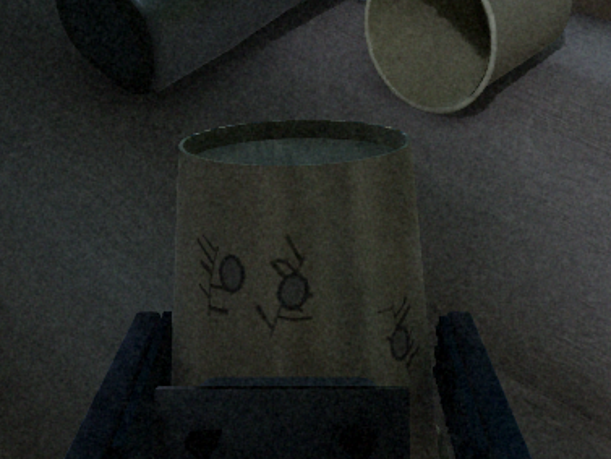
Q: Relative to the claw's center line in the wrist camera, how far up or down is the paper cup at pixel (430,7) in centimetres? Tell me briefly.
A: I'd say 5.9 cm up.
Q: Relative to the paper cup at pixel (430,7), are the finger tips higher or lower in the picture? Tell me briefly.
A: In the picture, the finger tips appear lower than the paper cup at pixel (430,7).
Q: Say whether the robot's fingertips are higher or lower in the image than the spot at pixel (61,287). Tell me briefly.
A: In the image, the robot's fingertips appear lower than the spot at pixel (61,287).
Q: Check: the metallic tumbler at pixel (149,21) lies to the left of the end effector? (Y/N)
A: Y
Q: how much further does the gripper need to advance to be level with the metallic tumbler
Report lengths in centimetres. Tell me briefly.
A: The metallic tumbler is 16.2 cm ahead.
